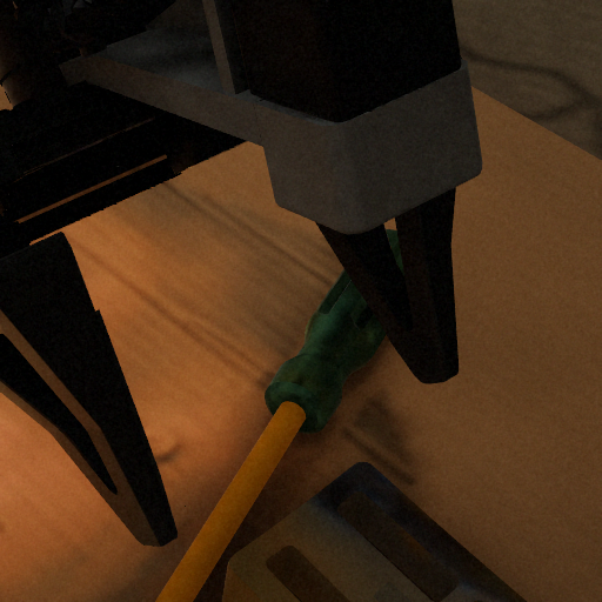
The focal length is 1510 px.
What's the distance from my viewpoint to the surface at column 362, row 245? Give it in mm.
390 mm or so.
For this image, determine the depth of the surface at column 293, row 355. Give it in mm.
About 538 mm.
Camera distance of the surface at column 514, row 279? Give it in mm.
Roughly 568 mm.
